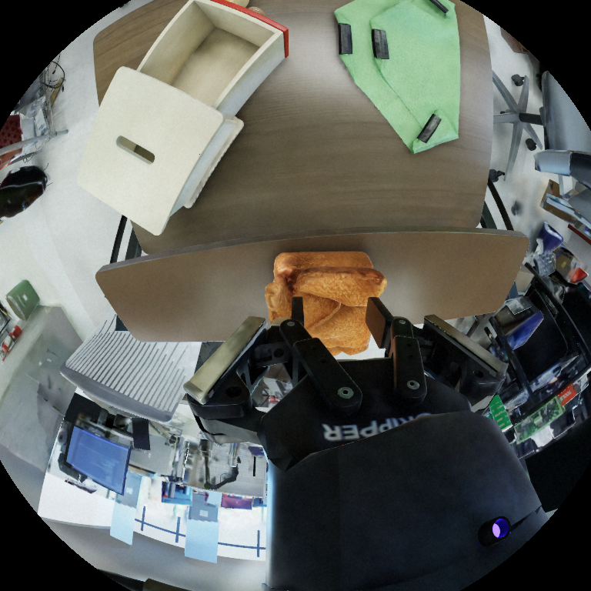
* **distance camera to the green cloth near 391,54:** 168 millimetres
* **the wooden box near 169,163 depth value:** 180 millimetres
* **far object the surface at 125,118 vs the surface at 348,137:** the surface at 348,137
* **the surface at 352,285 depth (from camera):** 191 millimetres
* **the grey office chair near 514,147 camera distance:** 588 millimetres
* **greater camera distance (the surface at 185,356, the surface at 315,255):** the surface at 185,356
* **foreground pick, the surface at 458,180 vs the surface at 157,152:** the surface at 157,152
* **straight-line distance the wooden box near 169,163 to the surface at 352,285:** 210 millimetres
